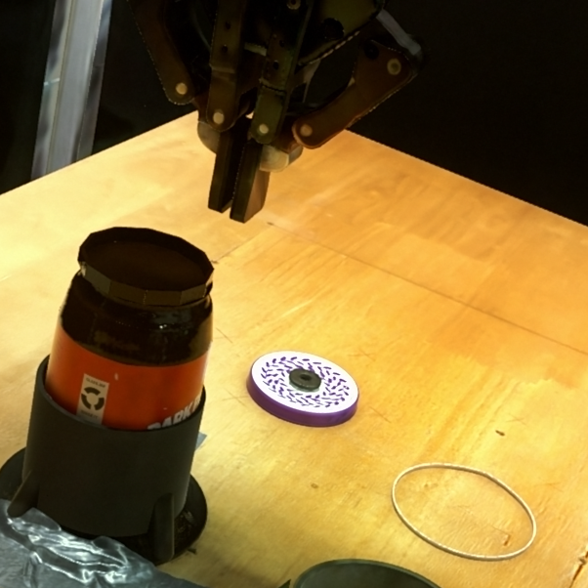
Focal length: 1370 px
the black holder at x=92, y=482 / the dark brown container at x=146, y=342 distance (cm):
7.4
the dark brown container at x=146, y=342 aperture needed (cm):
7.0
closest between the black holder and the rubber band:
black holder
